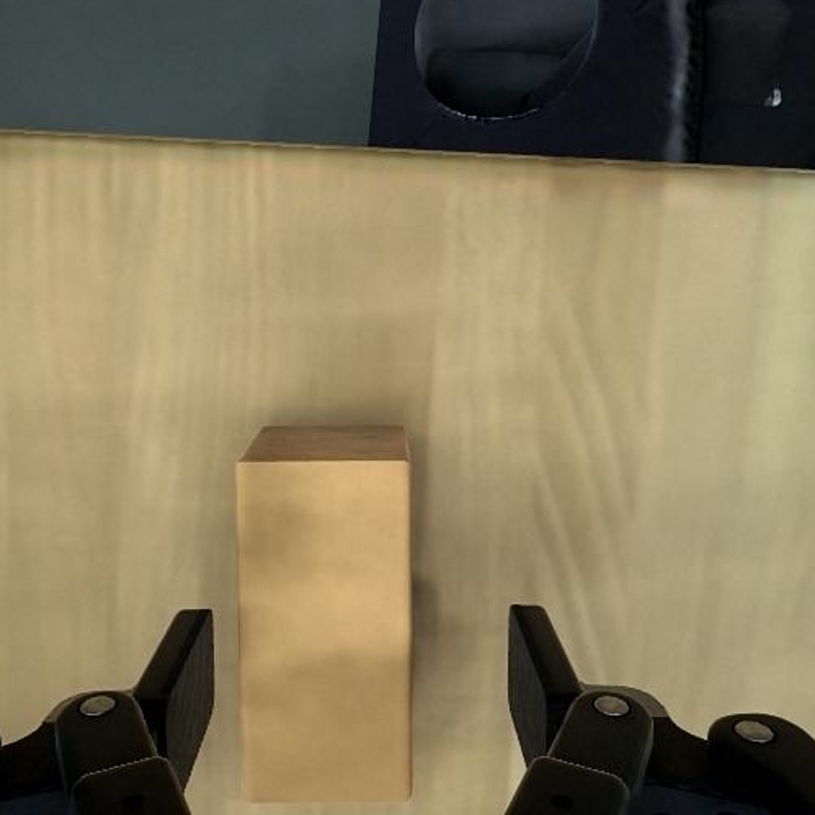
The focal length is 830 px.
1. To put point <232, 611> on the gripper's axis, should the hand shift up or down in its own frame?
down
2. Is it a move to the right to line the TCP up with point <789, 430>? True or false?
true
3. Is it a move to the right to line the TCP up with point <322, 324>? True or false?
false
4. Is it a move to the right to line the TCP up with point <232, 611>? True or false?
false
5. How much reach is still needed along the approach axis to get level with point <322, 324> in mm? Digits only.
40
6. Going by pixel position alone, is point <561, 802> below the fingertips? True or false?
true
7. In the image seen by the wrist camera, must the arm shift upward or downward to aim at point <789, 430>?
up
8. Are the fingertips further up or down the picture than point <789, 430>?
down
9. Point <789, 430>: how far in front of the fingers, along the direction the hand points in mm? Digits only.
39
